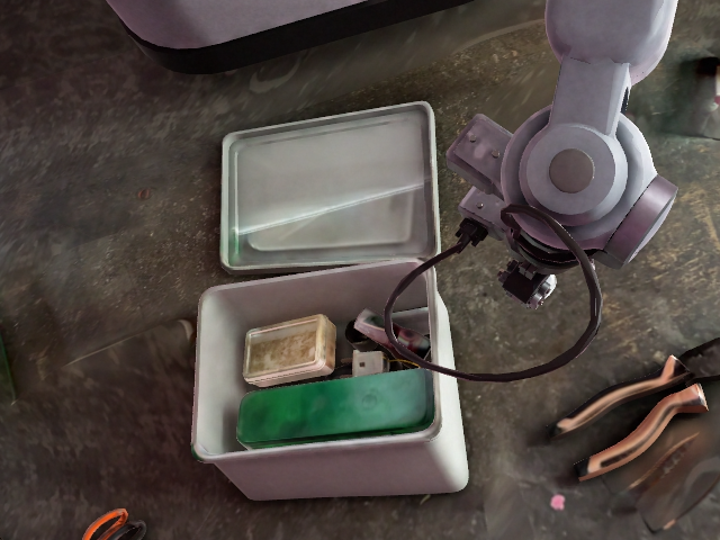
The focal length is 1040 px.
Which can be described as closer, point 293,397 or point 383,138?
point 293,397

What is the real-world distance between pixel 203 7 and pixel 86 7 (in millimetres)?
399

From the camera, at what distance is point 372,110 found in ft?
3.96

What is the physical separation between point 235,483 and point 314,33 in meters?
0.52

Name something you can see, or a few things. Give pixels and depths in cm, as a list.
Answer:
- scissors (110,532): 108.1 cm
- beige hinged box (302,339): 106.8 cm
- pliers (668,376): 94.3 cm
- tub lid (344,173): 119.7 cm

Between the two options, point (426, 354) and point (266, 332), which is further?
point (266, 332)

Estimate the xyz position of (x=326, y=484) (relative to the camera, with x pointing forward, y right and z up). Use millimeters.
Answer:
(1007, -32, -208)

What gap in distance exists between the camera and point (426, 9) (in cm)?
118.2

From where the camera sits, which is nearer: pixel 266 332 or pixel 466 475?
pixel 466 475

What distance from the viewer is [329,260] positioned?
1147 millimetres

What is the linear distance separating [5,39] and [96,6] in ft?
0.50

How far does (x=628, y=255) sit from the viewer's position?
63.4 cm

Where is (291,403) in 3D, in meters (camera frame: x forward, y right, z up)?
(1.021, -0.067, -0.131)

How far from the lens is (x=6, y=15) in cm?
154.4

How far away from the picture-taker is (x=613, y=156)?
607 millimetres

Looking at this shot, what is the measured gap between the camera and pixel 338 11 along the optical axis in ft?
3.88

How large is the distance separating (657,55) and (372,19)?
23.82 inches

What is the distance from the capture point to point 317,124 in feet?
4.05
